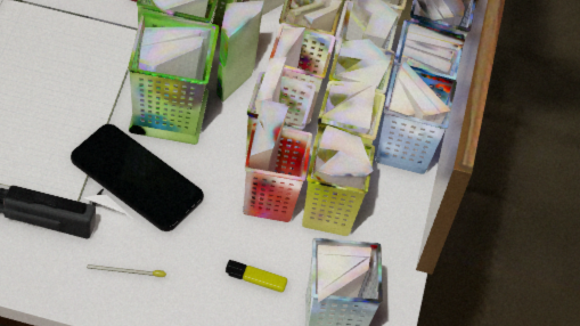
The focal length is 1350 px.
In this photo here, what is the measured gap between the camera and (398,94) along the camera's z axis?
5.403 ft

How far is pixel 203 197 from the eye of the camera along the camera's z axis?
1.65 meters

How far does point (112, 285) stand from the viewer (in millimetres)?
1571

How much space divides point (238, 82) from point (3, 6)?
1.090 feet

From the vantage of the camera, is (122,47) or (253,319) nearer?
(253,319)

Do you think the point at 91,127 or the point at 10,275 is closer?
the point at 10,275

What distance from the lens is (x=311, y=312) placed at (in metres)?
1.50

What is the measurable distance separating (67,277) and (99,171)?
0.15m

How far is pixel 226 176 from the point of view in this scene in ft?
5.52

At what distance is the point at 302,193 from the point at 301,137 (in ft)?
0.31

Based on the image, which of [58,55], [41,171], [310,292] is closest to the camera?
[310,292]

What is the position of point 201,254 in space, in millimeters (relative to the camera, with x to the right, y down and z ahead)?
(-106, 109, 1611)

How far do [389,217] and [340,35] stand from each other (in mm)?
246

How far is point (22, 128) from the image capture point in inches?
66.23

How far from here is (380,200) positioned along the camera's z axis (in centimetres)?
169.1

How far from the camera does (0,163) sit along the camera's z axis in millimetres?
1647

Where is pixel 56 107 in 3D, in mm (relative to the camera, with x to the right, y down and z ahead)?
(-295, -70, 1708)

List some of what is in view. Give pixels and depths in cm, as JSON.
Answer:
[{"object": "paper slips", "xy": [335, 153], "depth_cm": 158.3}, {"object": "small yellow basket", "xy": [338, 189], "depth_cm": 157.2}, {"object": "black smartphone", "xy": [109, 162], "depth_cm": 165.9}, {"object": "green plastic basket", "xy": [190, 131], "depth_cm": 169.2}]
